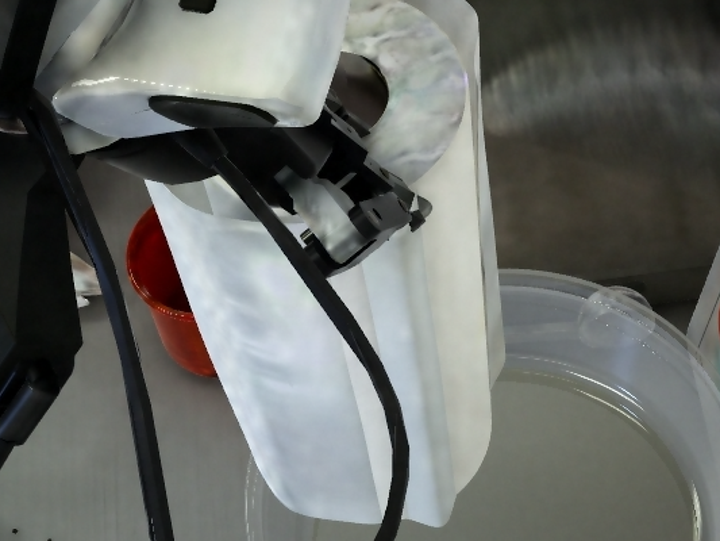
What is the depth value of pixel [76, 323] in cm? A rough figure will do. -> 51 cm from the camera.
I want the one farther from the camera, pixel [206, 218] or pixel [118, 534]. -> Pixel [118, 534], by depth.
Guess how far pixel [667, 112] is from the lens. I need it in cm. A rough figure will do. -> Maybe 112 cm.
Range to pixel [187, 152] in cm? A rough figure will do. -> 53 cm.
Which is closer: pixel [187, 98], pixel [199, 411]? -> I'd say pixel [187, 98].
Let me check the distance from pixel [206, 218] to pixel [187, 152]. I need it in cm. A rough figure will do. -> Roughly 12 cm in a straight line.
